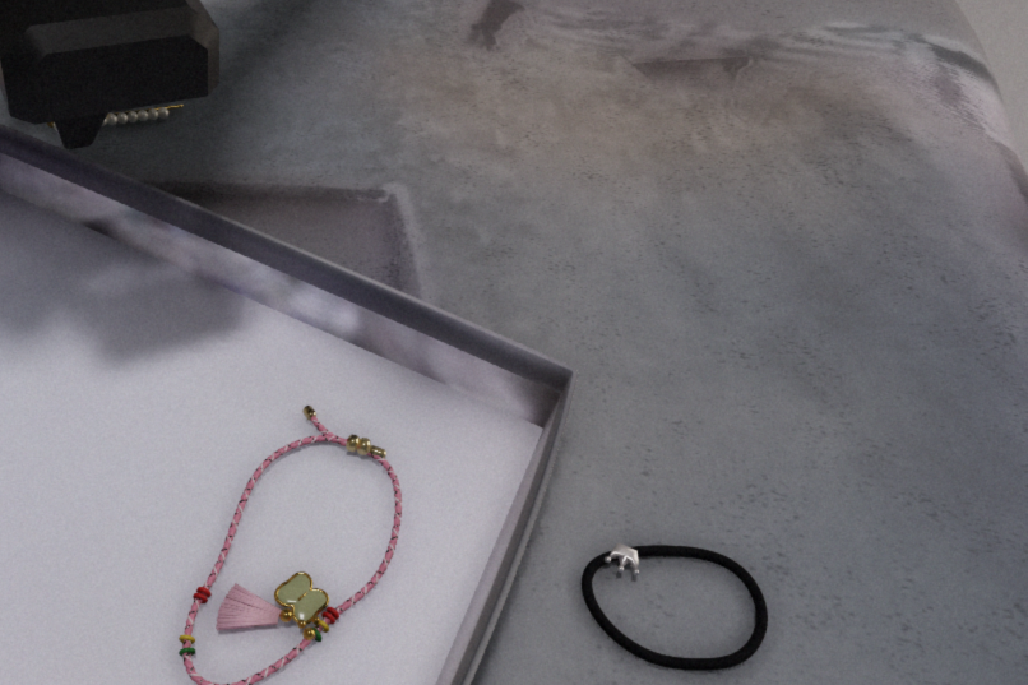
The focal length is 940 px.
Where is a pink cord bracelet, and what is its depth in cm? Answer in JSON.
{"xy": [237, 601], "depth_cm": 30.9}
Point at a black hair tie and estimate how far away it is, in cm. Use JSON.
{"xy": [598, 615], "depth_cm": 32.4}
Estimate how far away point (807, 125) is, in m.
0.506
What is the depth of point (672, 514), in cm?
35.7
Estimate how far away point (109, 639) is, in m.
0.299
